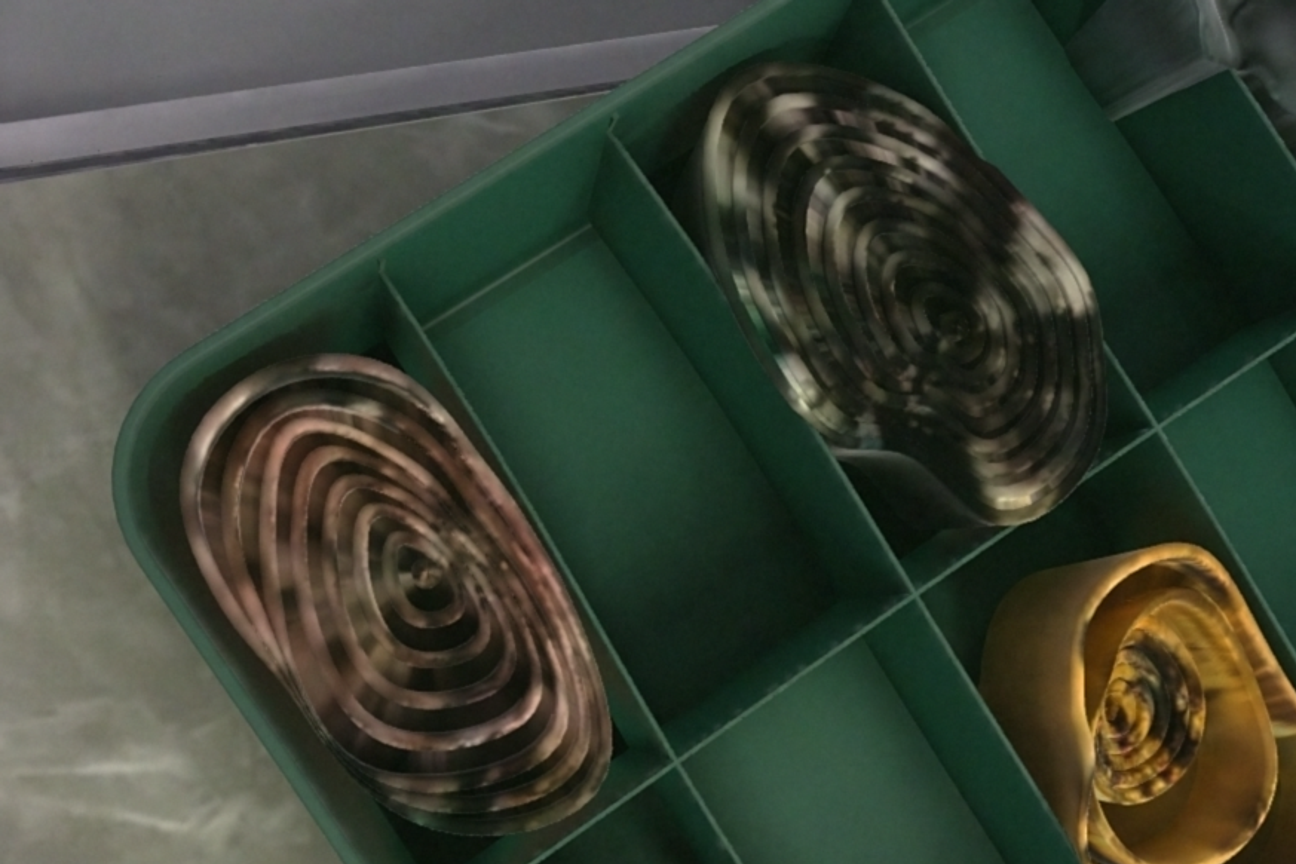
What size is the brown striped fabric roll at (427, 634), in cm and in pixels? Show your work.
Actual size ≈ 10.5 cm
Edges: (237, 383), (565, 816)
Size in pixels = sqrt((565 - 237)^2 + (816 - 383)^2) = 543 px
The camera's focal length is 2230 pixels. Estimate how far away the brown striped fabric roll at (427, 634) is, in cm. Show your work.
Depth = focal length * actual size / size in pixels = 2230 * 10.5 / 543 = 43.1 cm
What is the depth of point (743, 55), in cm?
45.6
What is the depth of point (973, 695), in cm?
45.0
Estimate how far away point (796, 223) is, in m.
0.450
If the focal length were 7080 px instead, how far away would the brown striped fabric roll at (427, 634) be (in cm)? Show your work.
Depth = focal length * actual size / size in pixels = 7080 * 10.5 / 543 = 136.9 cm
